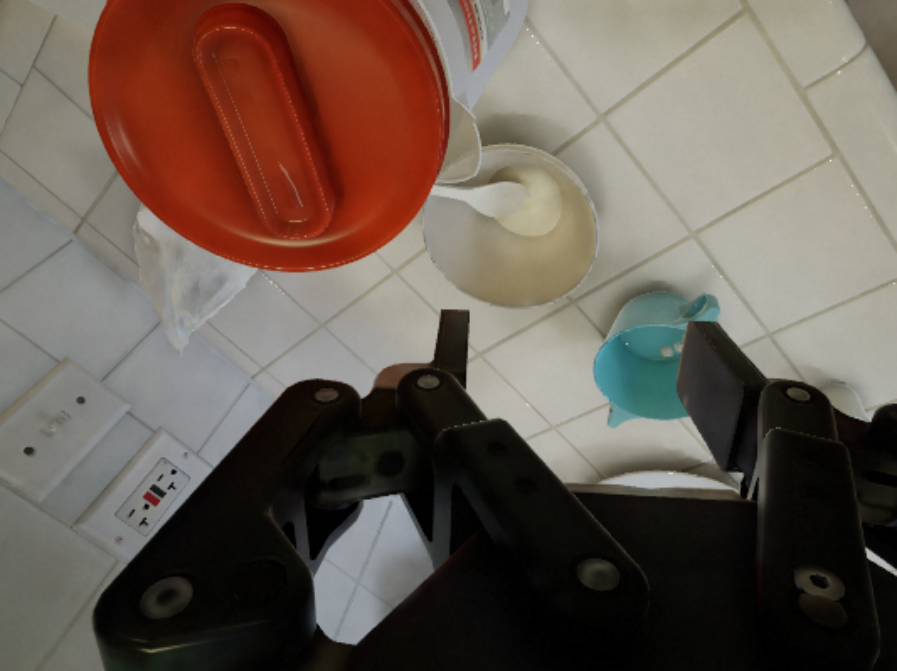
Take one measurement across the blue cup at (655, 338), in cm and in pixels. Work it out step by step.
Real size ≈ 10.4 cm
Endpoints: (632, 418), (669, 293)
Size in pixels = √((669 − 632)² + (418 − 293)²) = 130 px
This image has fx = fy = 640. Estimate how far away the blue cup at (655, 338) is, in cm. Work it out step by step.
Depth = focal length × real size ÷ size in pixels = 640 × 10.4 ÷ 130 = 51.2 cm
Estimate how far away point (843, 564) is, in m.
0.077
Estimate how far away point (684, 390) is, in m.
0.166
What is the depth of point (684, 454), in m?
0.621
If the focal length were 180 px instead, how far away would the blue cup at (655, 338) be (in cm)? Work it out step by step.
Depth = focal length × real size ÷ size in pixels = 180 × 10.4 ÷ 130 = 14.4 cm
